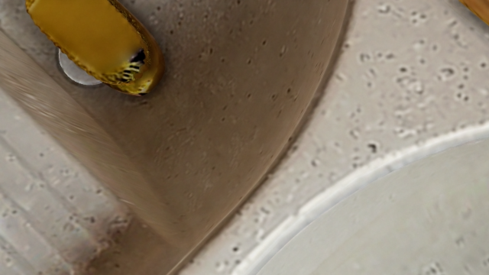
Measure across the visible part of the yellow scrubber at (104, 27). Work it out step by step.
Real span: about 6.7 cm
Endpoints: (73, 62), (124, 6)
Span in the image = sqrt((124 - 73)^2 + (62 - 6)^2) = 76 px
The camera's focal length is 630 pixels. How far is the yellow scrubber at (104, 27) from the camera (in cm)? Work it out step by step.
Distance from the camera = focal length * real span / span in the image = 630 * 6.7 / 76 = 55.5 cm
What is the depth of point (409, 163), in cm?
33.1
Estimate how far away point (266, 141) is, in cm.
43.6
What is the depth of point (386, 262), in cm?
44.7
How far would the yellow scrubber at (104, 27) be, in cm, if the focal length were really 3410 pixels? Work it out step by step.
Distance from the camera = focal length * real span / span in the image = 3410 * 6.7 / 76 = 300.6 cm
